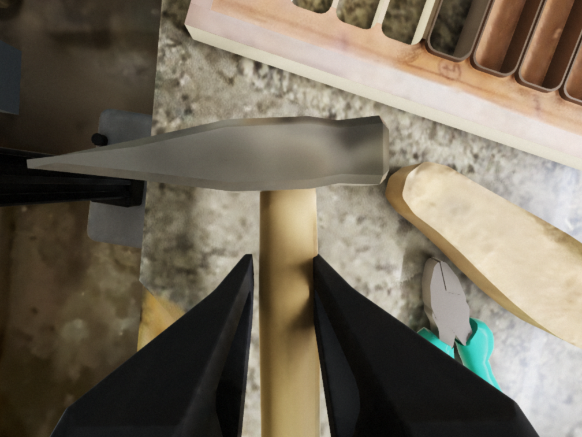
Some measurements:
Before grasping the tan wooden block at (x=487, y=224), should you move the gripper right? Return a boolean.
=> True
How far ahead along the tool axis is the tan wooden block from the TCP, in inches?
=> 0.9
